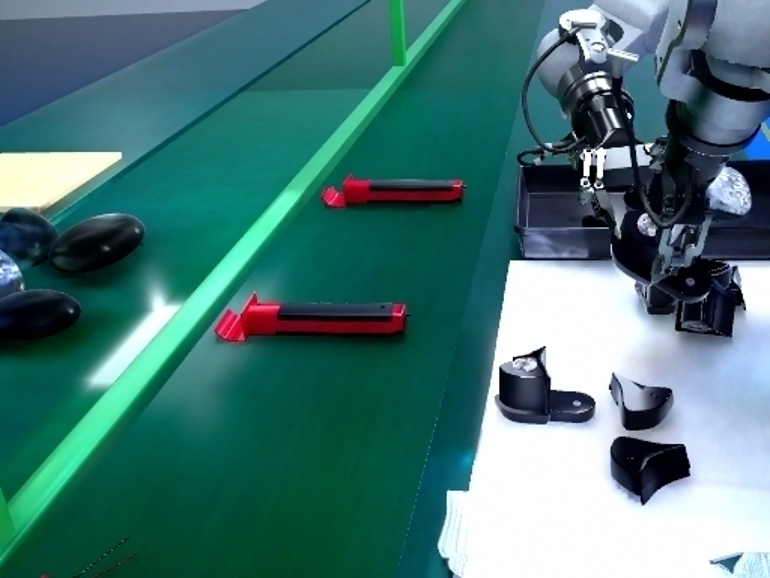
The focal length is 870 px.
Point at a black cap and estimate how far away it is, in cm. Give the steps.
Position in the image: (651, 473)
Edges: (610, 467), (683, 477)
Apparent span = √((683 − 610)² + (477 − 467)²) = 74 px
Physical span ≈ 7.2 cm
Depth = focal length × physical span / apparent span = 870 × 7.2 / 74 = 84.6 cm
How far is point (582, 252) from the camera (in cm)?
127.3
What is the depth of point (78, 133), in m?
2.169
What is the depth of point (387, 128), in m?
2.060
